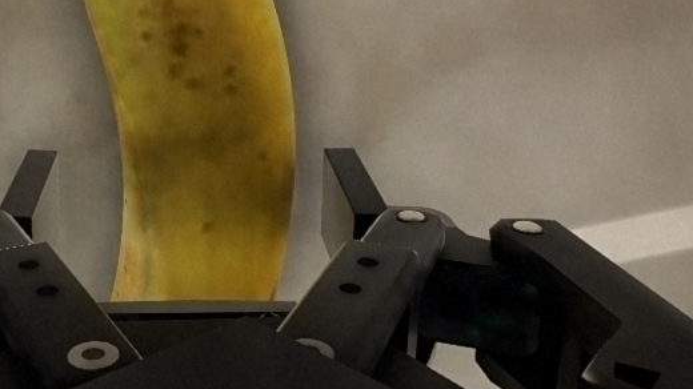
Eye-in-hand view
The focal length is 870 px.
How far does the surface at x=95, y=247 lie from the point of view of this shot?
Answer:
Around 0.218 meters.
How far does the yellow banana at x=177, y=63 lie from the point of view of this shot?
Answer:
Around 0.169 meters.
How far does the surface at x=648, y=185 lie from the point of view of this shot?
Answer:
Around 0.240 meters.
How far does the surface at x=169, y=388 lie from the point of view of this shot?
Answer:
Around 0.067 meters.
How far does the surface at x=640, y=332 lie from the point of view of this shot?
Answer:
Around 0.127 meters.
